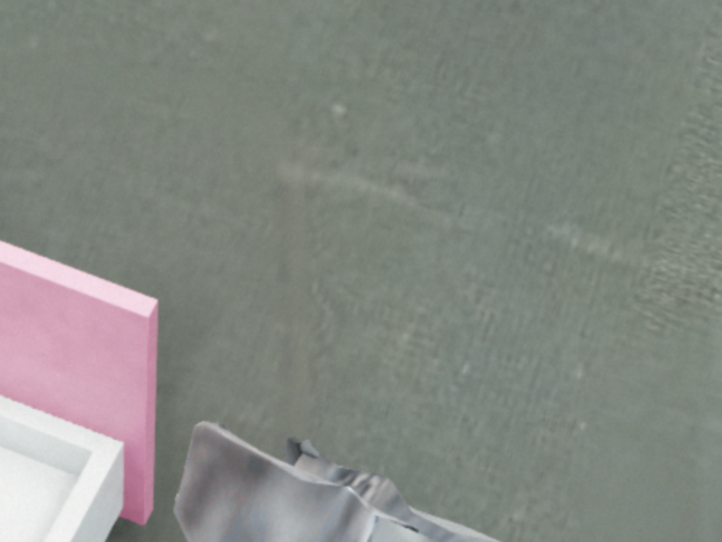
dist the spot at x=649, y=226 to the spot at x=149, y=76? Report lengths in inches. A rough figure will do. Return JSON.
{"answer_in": 4}

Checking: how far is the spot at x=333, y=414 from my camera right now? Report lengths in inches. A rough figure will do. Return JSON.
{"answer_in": 30}

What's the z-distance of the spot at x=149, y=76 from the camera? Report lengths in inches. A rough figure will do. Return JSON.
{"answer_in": 32}

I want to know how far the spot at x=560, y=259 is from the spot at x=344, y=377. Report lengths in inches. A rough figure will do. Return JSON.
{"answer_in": 2}

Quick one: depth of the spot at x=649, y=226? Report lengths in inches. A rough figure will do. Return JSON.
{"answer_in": 31}

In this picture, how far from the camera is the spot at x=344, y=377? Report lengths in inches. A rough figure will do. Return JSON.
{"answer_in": 31}

